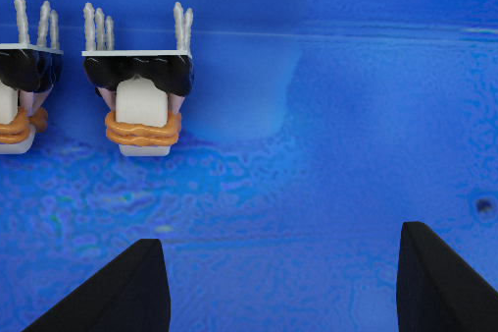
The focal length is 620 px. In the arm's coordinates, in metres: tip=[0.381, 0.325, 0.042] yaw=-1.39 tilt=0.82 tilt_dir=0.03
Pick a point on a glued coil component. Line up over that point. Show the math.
Glued coil component: pixel (128, 84)
Spot straight below the gripper: (247, 278)
Error right in the picture ~ -0.033 m
Error up in the picture ~ 0.048 m
Picture right, in the arm's axes = (cos(yaw), sin(yaw)) = (cos(-1.39), sin(-1.39)) = (0.180, -0.984)
Picture up, in the arm's axes = (-sin(yaw), cos(yaw)) = (0.984, 0.180)
Move = error right * picture right + error up * picture up = -0.033 * (0.180, -0.984) + 0.048 * (0.984, 0.180) = (0.041, 0.041) m
New position = tip + move = (0.381, 0.325) + (0.041, 0.041) = (0.422, 0.366) m
Length of the move = sqrt(0.041**2 + 0.041**2) = 0.058 m
Lined up to begin with (within 0.02 m)? 0.058 >= 0.02, so no
